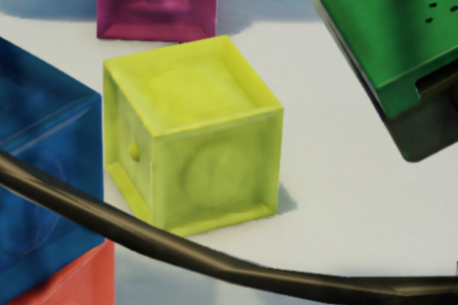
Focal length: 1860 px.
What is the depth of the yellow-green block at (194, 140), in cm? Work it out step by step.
Physical size: about 7.6 cm
Endpoints: (175, 45), (212, 230)
Size in the image = sqrt((212 - 175)^2 + (230 - 45)^2) = 189 px
Depth = focal length * physical size / size in the image = 1860 * 7.6 / 189 = 74.8 cm
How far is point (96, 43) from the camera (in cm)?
83.8
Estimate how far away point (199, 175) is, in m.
0.715
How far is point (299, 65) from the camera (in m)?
0.822
